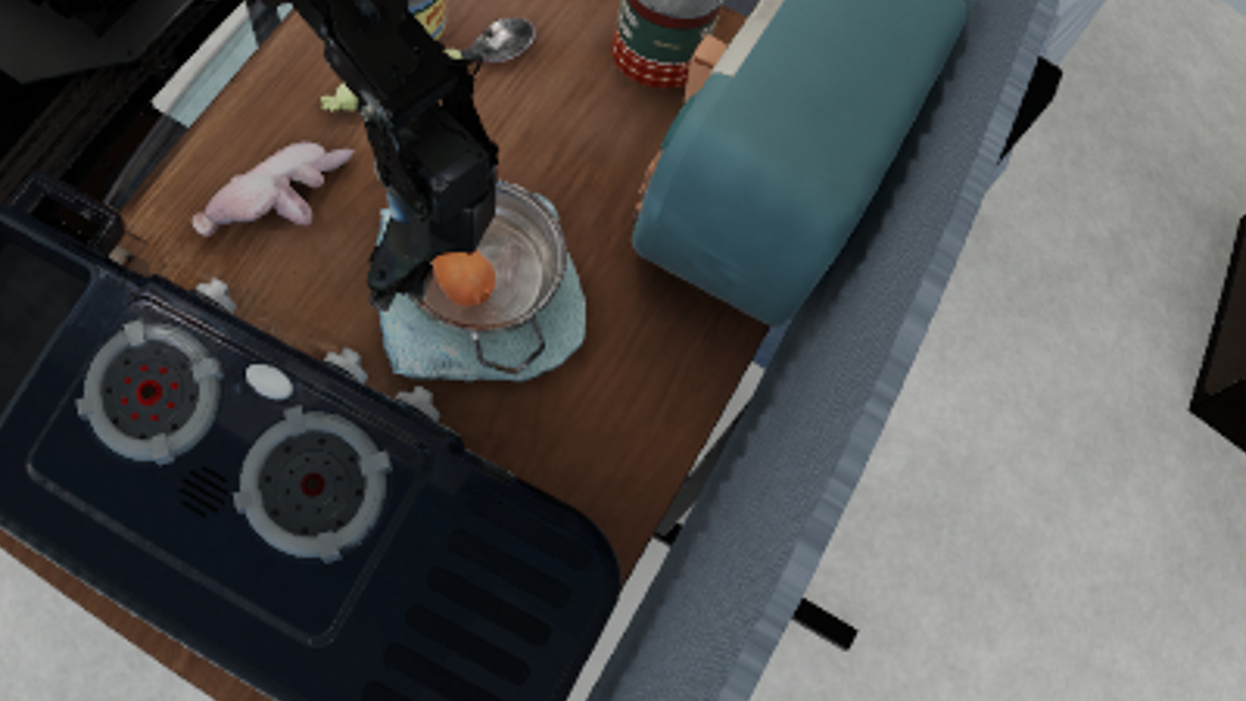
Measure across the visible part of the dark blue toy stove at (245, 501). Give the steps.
Real size: about 17.7 cm
Opposite edges: (161, 631), (334, 364)
Apparent size = sqrt((334 - 161)^2 + (631 - 364)^2) = 318 px
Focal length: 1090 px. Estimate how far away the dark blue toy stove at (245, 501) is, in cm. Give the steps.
Depth = focal length * real size / apparent size = 1090 * 17.7 / 318 = 60.7 cm
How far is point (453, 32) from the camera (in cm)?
71.3
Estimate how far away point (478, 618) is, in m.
0.572
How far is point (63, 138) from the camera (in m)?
0.730
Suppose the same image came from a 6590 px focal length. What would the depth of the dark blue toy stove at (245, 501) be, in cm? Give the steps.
Depth = focal length * real size / apparent size = 6590 * 17.7 / 318 = 366.8 cm
